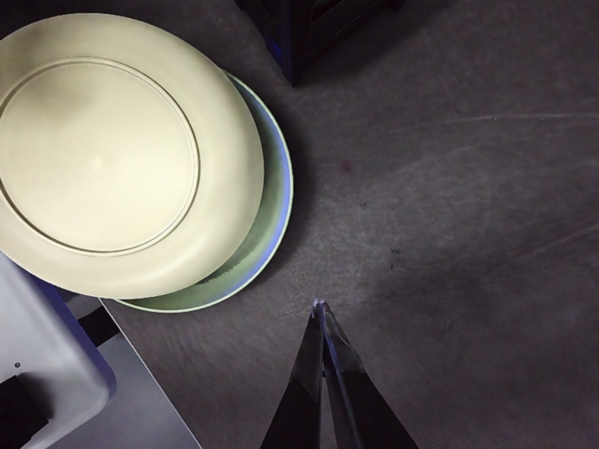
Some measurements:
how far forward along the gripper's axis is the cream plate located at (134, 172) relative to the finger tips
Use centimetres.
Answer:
approximately 6.4 cm
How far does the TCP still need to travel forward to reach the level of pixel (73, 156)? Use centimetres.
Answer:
approximately 6.5 cm
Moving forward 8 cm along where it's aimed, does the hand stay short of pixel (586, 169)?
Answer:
yep
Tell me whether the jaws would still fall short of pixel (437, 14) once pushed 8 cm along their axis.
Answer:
yep
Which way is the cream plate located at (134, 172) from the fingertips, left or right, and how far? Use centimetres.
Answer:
left: 11.2 cm
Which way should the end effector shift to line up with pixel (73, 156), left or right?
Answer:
left
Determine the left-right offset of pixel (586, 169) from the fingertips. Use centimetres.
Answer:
right: 23.7 cm
